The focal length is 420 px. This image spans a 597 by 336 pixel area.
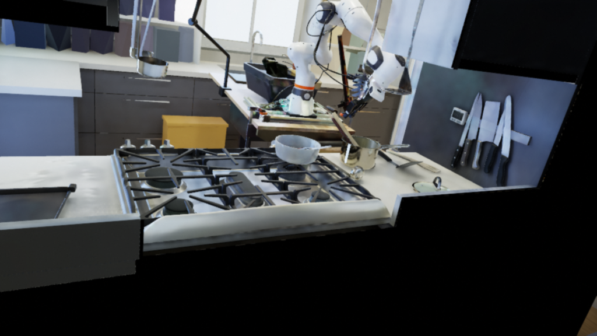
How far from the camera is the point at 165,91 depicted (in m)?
3.243

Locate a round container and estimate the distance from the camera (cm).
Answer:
(288, 145), 168.4 cm

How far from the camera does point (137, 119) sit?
10.601 ft

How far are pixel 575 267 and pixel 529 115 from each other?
0.906 metres

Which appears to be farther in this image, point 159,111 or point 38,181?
point 159,111

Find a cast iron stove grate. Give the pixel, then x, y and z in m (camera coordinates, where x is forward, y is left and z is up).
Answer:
(217, 191), at (1.289, 0.249, -0.071)

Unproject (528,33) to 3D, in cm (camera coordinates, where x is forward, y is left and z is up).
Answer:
(124.6, -68.5, 40.0)

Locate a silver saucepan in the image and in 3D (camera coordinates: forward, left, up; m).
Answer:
(347, 154), at (1.754, -0.204, 0.055)

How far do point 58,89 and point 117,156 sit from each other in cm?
110.6

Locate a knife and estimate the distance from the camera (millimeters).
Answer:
(459, 147), 1895 millimeters

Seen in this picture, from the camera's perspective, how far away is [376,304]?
1.430 m

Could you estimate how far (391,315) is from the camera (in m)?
1.492

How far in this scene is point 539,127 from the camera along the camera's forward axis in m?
1.588

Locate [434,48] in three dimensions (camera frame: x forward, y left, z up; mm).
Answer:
(1225, -398, 349)

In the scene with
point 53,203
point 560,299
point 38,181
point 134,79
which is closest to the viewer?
point 53,203

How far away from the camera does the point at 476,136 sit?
183.5 cm

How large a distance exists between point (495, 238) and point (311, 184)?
76.4 cm

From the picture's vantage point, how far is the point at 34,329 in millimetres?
913

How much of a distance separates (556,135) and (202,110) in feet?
8.499

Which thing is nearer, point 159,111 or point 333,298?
point 333,298

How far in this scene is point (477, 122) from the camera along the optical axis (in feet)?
5.959
